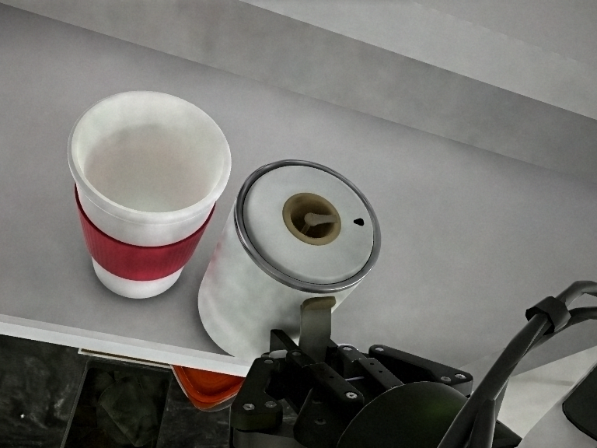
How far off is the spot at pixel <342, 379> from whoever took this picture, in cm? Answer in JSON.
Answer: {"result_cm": 24.3}
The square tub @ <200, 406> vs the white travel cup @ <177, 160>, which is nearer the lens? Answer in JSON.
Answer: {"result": "white travel cup"}
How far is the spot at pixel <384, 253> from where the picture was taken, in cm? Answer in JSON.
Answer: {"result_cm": 48.0}
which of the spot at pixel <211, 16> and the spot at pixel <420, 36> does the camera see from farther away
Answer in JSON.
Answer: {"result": "spot at pixel <211, 16>"}
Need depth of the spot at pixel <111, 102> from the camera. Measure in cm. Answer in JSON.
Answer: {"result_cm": 28.9}
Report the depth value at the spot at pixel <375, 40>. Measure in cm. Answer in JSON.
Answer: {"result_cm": 16.1}
